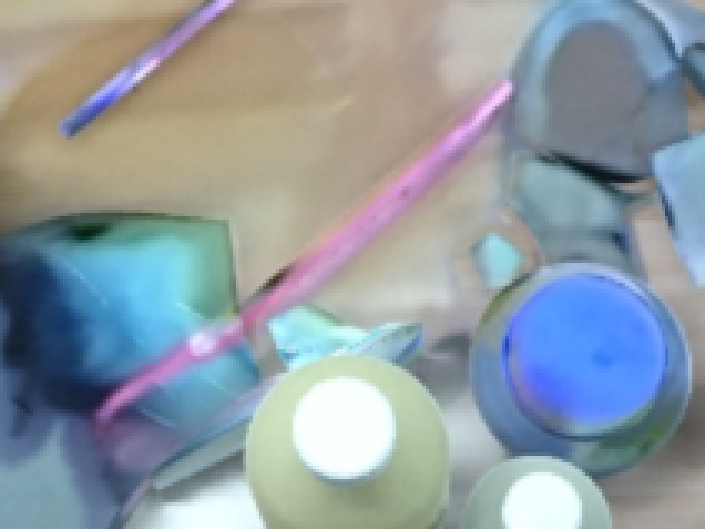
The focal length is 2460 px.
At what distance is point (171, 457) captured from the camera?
115.6 centimetres

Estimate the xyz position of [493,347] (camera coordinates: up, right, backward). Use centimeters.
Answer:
(-3.9, 6.6, -114.5)

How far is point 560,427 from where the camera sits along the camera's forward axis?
1.112m

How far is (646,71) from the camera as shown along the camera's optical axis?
1240 mm

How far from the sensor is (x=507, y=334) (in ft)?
3.688

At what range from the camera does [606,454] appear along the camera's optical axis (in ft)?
3.716

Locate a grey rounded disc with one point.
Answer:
[610,68]

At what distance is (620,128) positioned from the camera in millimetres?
1233

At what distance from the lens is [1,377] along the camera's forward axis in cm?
118.0

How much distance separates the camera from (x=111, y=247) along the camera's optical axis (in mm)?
1210

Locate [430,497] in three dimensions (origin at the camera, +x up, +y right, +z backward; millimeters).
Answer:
(-95, 32, -1007)
